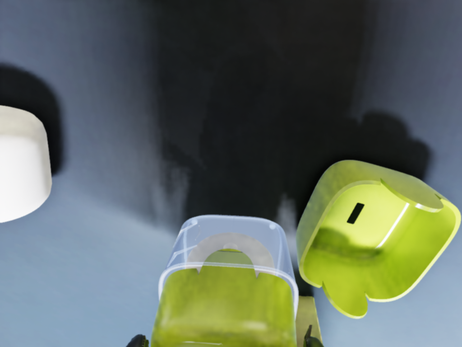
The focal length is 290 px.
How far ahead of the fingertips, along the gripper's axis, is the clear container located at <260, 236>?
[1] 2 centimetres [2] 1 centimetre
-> 1
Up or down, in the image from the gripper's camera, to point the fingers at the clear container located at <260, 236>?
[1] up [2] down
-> 1
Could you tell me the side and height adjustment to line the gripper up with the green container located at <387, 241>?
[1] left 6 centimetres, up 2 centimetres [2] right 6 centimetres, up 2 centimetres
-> 2
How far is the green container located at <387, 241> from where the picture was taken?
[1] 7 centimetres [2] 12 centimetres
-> 2
